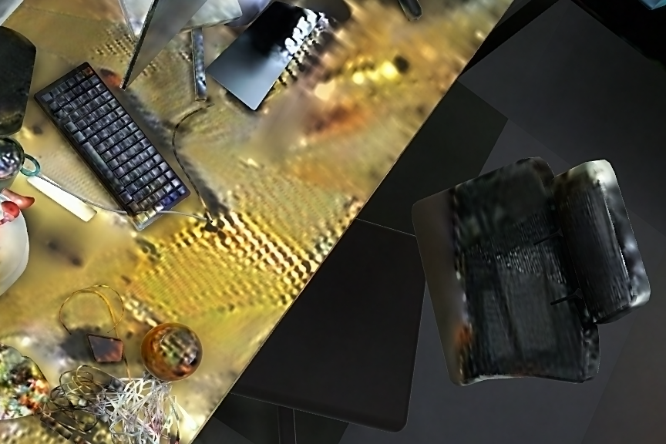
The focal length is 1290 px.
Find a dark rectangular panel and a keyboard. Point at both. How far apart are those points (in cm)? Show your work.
Dark rectangular panel: pixel (282, 36), depth ≈ 265.0 cm
Keyboard: pixel (132, 184), depth ≈ 242.4 cm
Difference in the image plane ≈ 42.1 cm
Depth difference = 265.0 − 242.4 = 22.6 cm
Straight-line distance = √(difference in the image plane² + depth difference²) = √(42.1² + 22.6²) = 47.8 cm
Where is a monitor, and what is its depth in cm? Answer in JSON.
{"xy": [166, 12], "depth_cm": 218.6}
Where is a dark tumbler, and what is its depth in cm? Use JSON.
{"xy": [3, 153], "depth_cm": 225.7}
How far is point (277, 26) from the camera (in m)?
2.653
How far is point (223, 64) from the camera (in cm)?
258.9
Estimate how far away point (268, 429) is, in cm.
321.1
